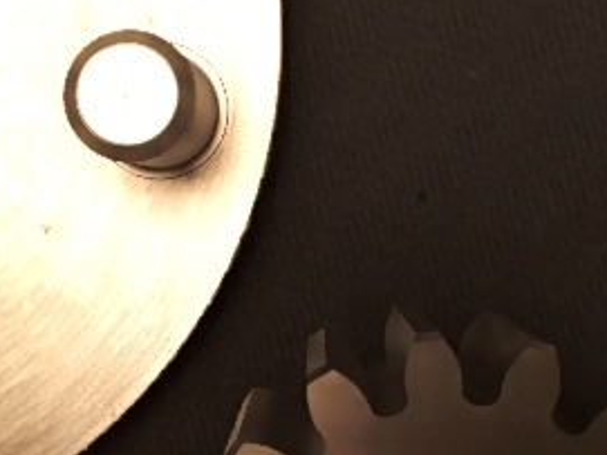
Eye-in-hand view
What's the depth of the spot at (x=238, y=61) in this frame (centimetres)? Reply in plain English.
Answer: Measured from the camera, the spot at (x=238, y=61) is 14.7 centimeters away.
Kindly provide the distance between the spot at (x=238, y=61) and the spot at (x=247, y=189). Answer in centimetres. Reply in plain English.
Answer: A string stretched from the spot at (x=238, y=61) to the spot at (x=247, y=189) would measure 1.6 centimeters.
What depth does the camera see the spot at (x=204, y=3) at (centimetres)? Reply in plain English.
Answer: From where the picture was taken, the spot at (x=204, y=3) is about 14.7 centimeters away.
